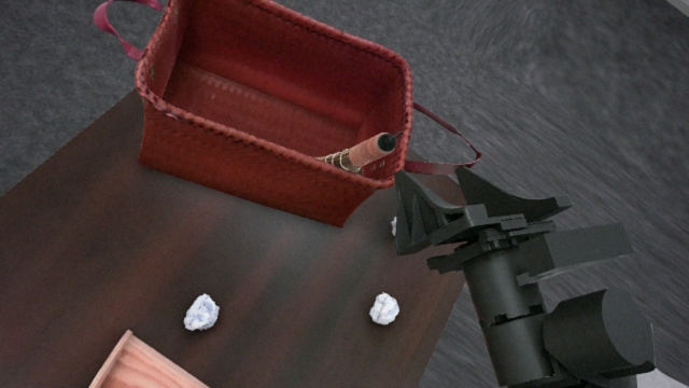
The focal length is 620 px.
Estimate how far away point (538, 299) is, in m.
0.506
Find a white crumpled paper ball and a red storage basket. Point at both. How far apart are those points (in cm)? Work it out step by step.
White crumpled paper ball: pixel (201, 320), depth ≈ 78.6 cm
Red storage basket: pixel (236, 61), depth ≈ 100.3 cm
Difference in the image plane ≈ 37.2 cm
Depth difference = 100.3 - 78.6 = 21.7 cm
Distance = sqrt(difference in the image plane^2 + depth difference^2) = sqrt(37.2^2 + 21.7^2) = 43.1 cm
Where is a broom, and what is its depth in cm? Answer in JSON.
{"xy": [356, 155], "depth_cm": 75.3}
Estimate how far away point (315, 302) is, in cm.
90.2
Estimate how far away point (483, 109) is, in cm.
238.7
